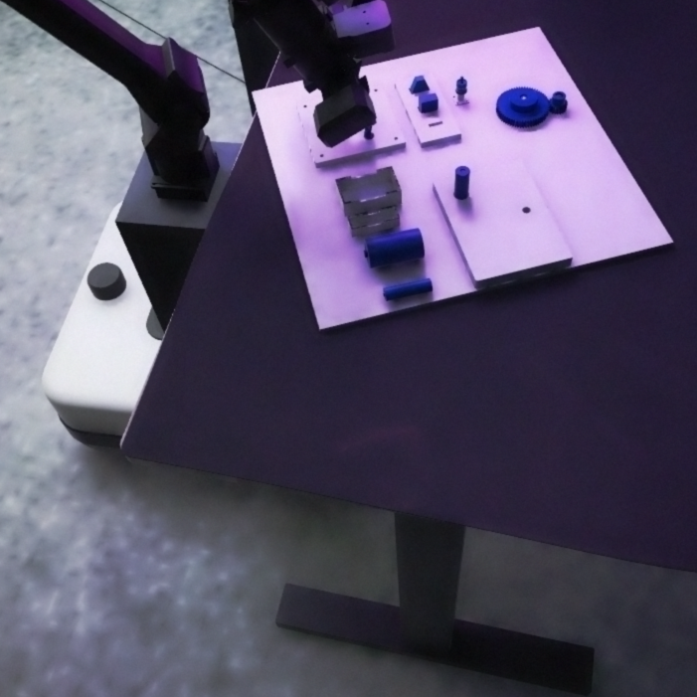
pixel (608, 189)–the large blue cylinder at pixel (384, 244) distance (m) = 0.267
pixel (261, 680) vs pixel (308, 486) closest = pixel (308, 486)
pixel (64, 196) distance from viewpoint (m) = 2.074
Distance (the thin blue rod at pixel (408, 288), pixel (308, 486)) (m) = 0.231
